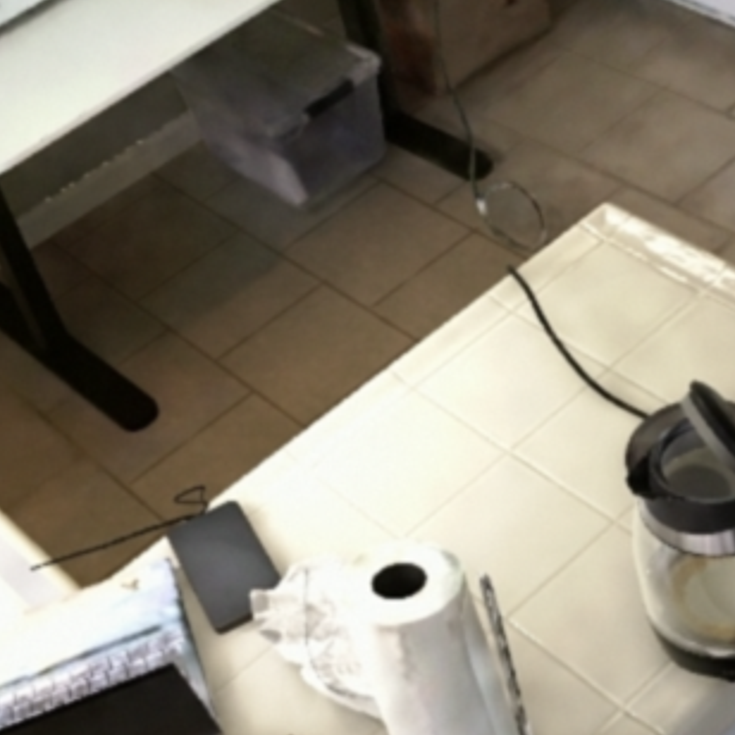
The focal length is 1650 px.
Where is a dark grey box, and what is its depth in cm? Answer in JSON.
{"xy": [232, 557], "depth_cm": 167.4}
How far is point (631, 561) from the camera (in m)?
1.585
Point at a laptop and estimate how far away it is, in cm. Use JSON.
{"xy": [29, 671], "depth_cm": 160.2}
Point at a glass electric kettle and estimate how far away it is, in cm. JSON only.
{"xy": [702, 523], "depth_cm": 134.8}
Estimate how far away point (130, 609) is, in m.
1.639
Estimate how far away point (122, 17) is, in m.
3.004
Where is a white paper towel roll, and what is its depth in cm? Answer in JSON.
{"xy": [435, 659], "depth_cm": 125.3}
